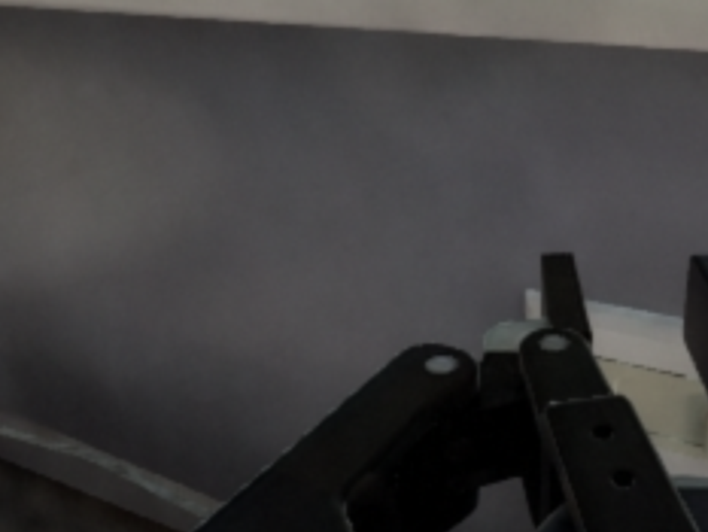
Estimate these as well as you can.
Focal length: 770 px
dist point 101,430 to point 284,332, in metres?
0.196 m.
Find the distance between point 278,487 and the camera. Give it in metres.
0.097 m.
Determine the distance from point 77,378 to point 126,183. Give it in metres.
0.161 m.
